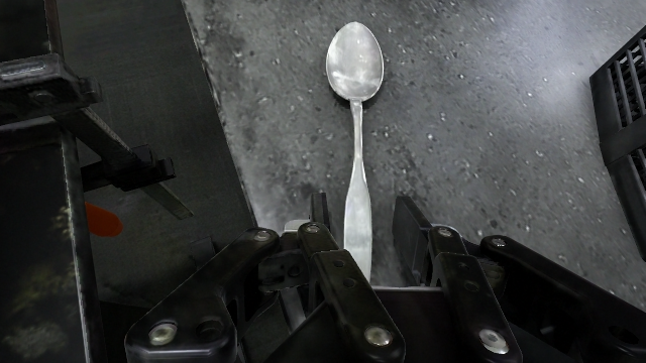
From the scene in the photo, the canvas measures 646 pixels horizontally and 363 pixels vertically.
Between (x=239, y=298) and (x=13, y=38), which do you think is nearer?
(x=239, y=298)

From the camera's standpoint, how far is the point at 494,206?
0.629 ft

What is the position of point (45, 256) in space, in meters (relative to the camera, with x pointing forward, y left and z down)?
(0.159, 0.136, 0.037)

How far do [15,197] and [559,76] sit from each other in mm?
354

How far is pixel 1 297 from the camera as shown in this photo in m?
0.150

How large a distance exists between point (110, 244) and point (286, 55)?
1.147 m

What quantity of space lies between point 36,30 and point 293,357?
10.77 inches

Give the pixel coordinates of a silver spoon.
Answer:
(358, 80)

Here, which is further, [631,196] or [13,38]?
[13,38]

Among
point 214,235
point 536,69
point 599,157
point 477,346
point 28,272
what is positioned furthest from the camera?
point 214,235

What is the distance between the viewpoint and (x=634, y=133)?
19.1cm

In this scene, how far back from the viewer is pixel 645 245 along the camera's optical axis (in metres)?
0.183

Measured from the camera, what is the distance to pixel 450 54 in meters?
0.240

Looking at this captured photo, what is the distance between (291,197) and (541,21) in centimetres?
25.2

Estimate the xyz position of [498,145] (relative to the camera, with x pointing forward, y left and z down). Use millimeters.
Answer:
(210, -113, -23)

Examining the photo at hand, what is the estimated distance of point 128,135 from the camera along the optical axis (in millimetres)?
1268

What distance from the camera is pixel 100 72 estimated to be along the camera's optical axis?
138.3 cm

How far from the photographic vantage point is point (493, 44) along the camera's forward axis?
0.248 metres
